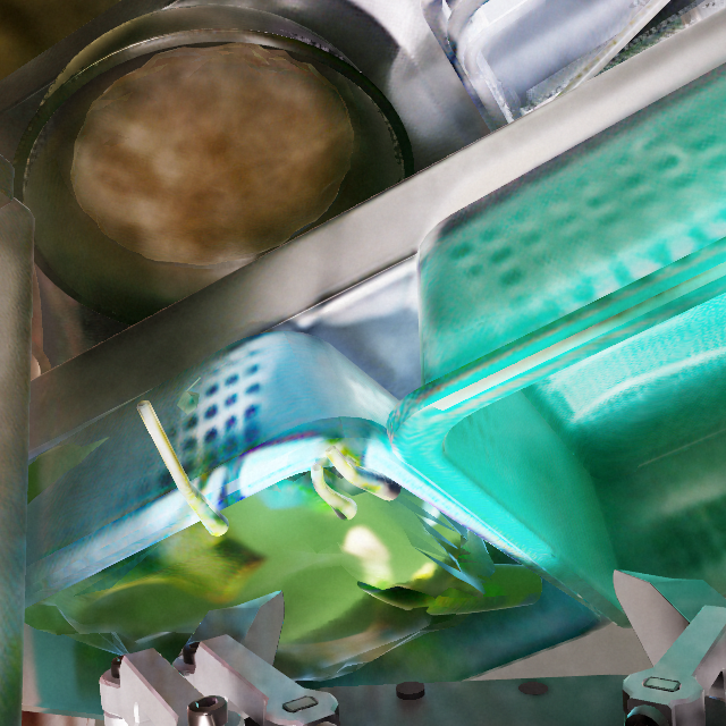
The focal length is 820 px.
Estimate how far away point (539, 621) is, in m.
0.545
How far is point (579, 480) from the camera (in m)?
0.502
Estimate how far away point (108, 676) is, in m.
0.153
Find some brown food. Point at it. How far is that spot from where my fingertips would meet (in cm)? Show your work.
Where the fingertips would meet: pixel (446, 583), depth ≈ 23.0 cm
Brown food: pixel (167, 192), depth ≈ 61.4 cm
Ahead = object depth − fingertip depth = 61.4 − 23.0 = 38.4 cm
Right of the fingertips ≈ -17.2 cm
Down from the fingertips ≈ -18.9 cm
Straight-line distance = √(ahead² + right² + down²) = √(38.4² + (-17.2)² + (-18.9)²) = 46.1 cm
